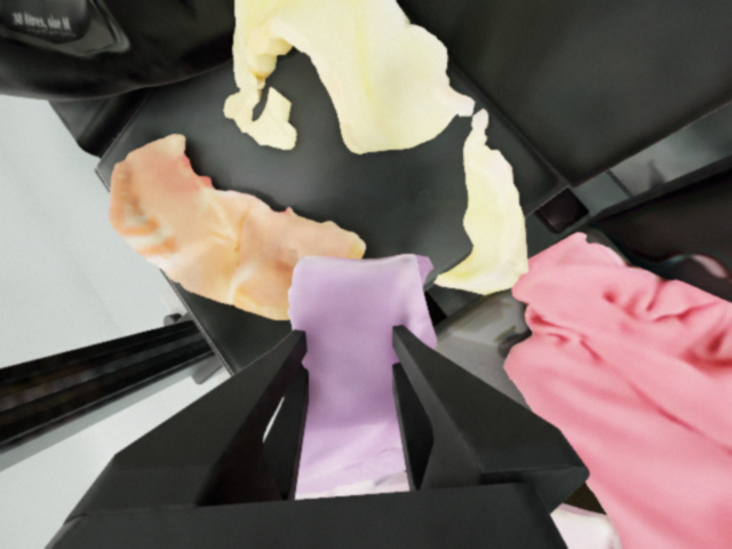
Question: Who's closer to the camera, the pale yellow towel @ [387, 53] or the point at [214, 153]?
Answer: The pale yellow towel @ [387, 53]

Question: Measure the straight-line distance from the orange towel @ [222, 237] to the pale yellow towel @ [387, 53].
Answer: About 279 mm

Question: Identify whichever of the orange towel @ [222, 237] and the point at [699, 470] lies farther from the camera.
Answer: The orange towel @ [222, 237]

Question: Distance between the point at [93, 432] and the point at [699, 470] please
Answer: About 1814 mm

Question: What's the z-distance of the point at [176, 265] from the camera?
Answer: About 320 mm

Question: distance from camera to the point at [570, 213]?
Answer: About 270 mm

Question: What's the camera's distance to the point at [93, 432]?
Answer: About 1054 mm

